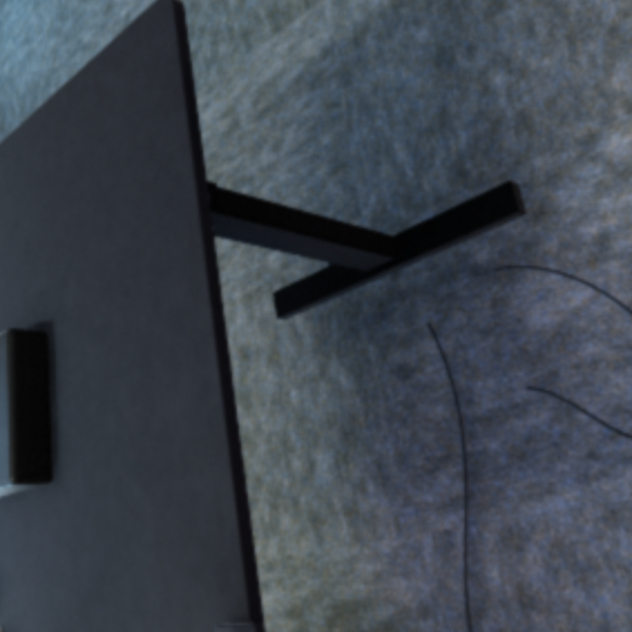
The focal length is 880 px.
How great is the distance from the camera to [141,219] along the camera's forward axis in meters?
1.037

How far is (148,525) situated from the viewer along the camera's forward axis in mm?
961

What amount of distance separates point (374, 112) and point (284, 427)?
0.720 meters

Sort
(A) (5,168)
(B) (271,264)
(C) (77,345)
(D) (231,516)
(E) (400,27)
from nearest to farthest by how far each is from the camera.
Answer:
(D) (231,516) → (C) (77,345) → (A) (5,168) → (E) (400,27) → (B) (271,264)

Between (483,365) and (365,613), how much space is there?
551 mm

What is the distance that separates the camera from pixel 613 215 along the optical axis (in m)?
1.529

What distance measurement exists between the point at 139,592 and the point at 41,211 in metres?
0.548

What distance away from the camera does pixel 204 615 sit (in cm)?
88.4

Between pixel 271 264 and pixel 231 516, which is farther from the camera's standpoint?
pixel 271 264

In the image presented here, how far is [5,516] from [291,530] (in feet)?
2.855

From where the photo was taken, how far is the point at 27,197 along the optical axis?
1238mm

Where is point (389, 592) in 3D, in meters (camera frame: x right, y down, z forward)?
(0.136, 0.532, 1.750)

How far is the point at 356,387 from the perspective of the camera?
1.863 m

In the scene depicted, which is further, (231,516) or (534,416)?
(534,416)

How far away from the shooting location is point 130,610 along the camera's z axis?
37.98 inches

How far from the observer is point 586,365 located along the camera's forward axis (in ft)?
5.030

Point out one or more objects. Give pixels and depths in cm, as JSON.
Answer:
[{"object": "computer", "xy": [7, 389], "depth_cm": 109.0}]

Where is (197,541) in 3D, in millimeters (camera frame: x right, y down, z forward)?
(-123, 229, 903)
